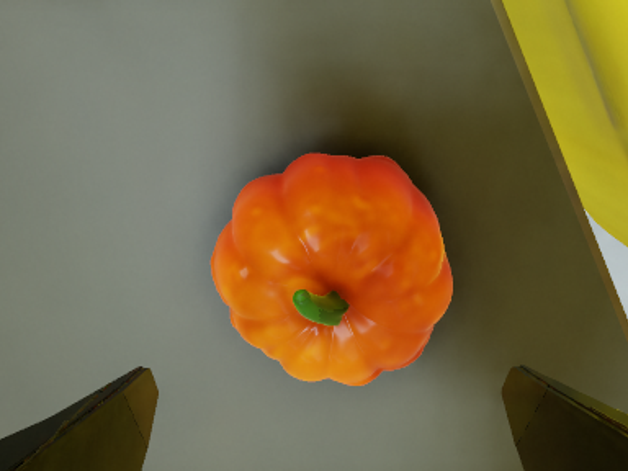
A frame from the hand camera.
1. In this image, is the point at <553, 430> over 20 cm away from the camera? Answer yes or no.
no
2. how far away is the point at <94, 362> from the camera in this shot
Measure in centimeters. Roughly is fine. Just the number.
23
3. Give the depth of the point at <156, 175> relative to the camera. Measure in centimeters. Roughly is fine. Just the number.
20
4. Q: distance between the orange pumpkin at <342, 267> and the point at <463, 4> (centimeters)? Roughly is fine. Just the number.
9
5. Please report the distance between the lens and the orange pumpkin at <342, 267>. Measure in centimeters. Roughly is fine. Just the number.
16
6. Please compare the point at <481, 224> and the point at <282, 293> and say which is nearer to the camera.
point at <282, 293>
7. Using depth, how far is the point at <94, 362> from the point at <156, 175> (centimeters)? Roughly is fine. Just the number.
9
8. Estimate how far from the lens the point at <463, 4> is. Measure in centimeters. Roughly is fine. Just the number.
18
